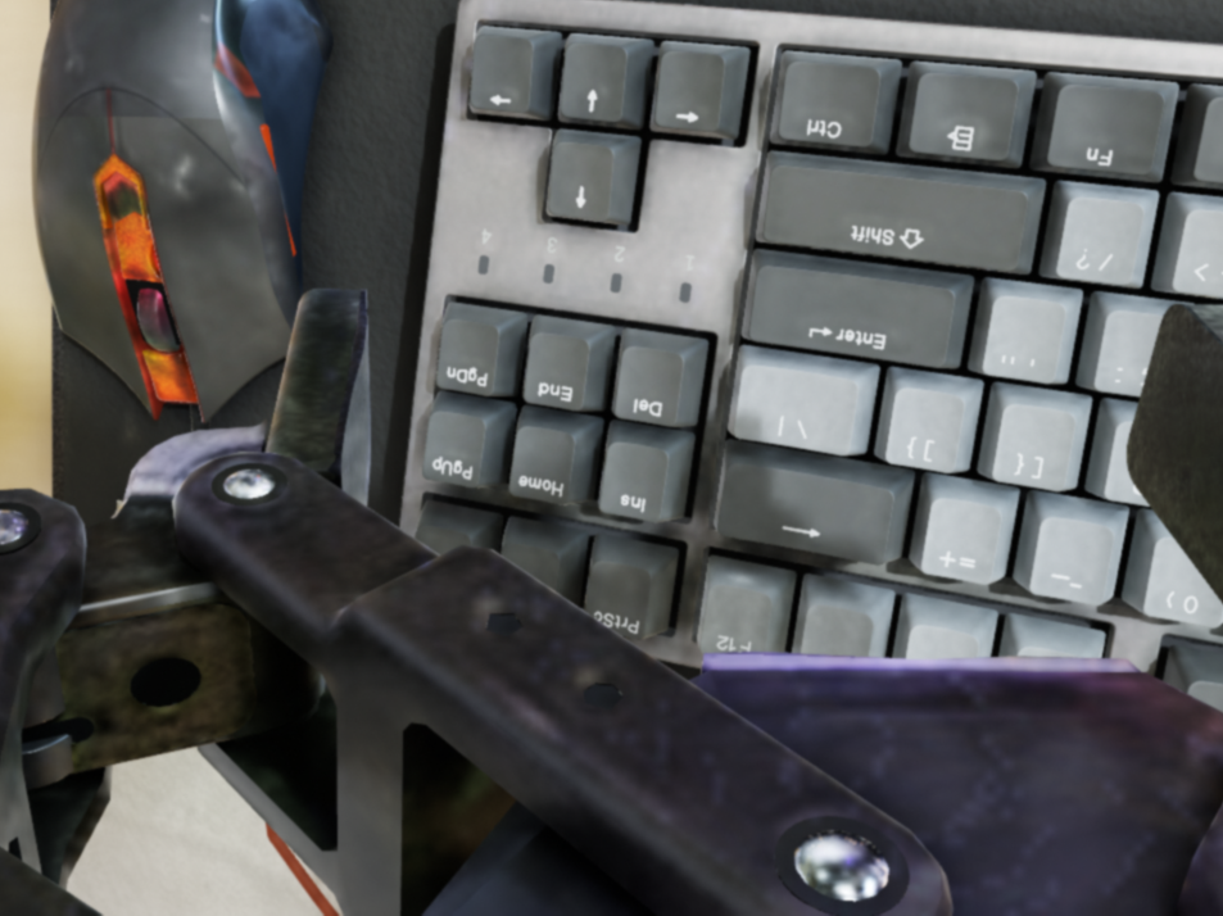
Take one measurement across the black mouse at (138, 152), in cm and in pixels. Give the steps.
True size ≈ 6.2 cm
Endpoints: (31, 139), (304, 173)
Apparent size = √((304 - 31)² + (173 - 139)²) = 275 px
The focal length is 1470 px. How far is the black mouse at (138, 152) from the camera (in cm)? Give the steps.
Depth = focal length · true size / apparent size = 1470 · 6.2 / 275 = 33.1 cm
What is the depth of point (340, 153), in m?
0.339
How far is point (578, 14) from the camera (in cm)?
29.6
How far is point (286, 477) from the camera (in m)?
0.117
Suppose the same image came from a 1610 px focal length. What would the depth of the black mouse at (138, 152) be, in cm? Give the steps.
Depth = focal length · true size / apparent size = 1610 · 6.2 / 275 = 36.3 cm
